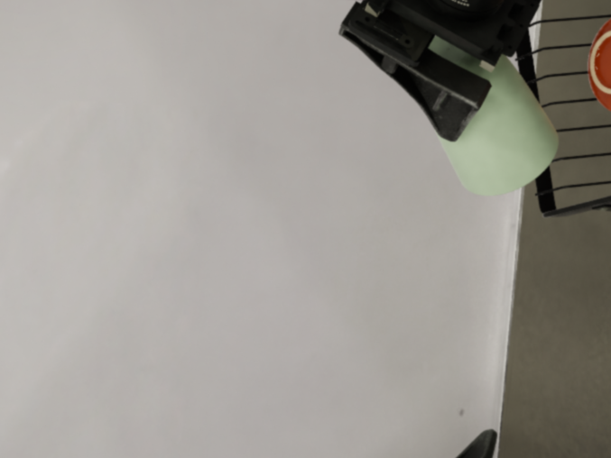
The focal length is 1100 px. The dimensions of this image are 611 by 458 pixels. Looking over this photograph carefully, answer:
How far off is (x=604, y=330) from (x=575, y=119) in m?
0.231

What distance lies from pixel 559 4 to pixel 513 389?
0.447 m

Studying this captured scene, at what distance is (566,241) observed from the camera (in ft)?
3.964

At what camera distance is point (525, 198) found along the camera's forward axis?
4.128ft

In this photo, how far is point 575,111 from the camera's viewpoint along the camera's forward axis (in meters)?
1.191

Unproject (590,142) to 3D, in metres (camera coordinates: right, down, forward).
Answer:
(0.308, -0.093, 1.174)

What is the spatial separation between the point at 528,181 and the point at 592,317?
1.507 feet

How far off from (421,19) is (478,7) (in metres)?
0.036

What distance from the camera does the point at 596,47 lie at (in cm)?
83.6

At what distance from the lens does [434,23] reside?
0.671m

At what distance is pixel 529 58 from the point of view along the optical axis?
3.015 feet

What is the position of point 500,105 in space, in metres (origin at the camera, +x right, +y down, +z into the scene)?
(0.131, -0.083, 0.735)

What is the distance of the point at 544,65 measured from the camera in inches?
48.30

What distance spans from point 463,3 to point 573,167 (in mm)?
577

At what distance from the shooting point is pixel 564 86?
3.947 ft

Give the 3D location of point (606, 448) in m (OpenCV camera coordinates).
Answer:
(0.322, 0.235, 1.170)

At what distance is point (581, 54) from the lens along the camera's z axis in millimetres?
1181
